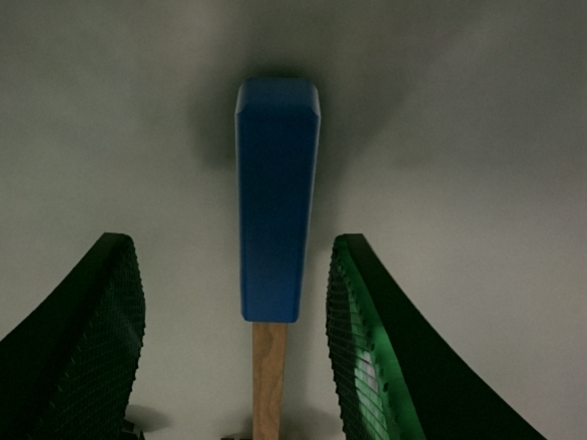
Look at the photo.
Q1. Compute the distance along the gripper's forward axis from the finger tips to the spot at (504, 212). Give it in millimetres.
A1. 26 mm forward.

Q2. From the fingertips, how far forward (along the gripper axis) is the spot at (392, 267) (millimetres)?
A2. That'd be 31 mm.

Q3. My fingers vs the spot at (585, 94): how far apart, left to right (millimetres)?
A3. It's 73 mm right.

